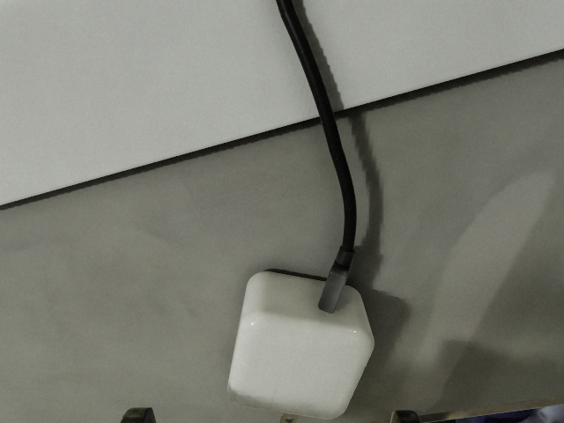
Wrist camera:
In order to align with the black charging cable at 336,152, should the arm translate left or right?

right

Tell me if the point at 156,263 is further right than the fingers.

no

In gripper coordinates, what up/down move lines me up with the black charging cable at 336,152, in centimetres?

8.2 up

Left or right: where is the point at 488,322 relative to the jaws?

right

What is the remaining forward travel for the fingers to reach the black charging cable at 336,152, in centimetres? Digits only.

1.5

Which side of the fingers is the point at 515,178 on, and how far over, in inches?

3.2 to the right

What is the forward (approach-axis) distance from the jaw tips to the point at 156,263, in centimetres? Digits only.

3.2

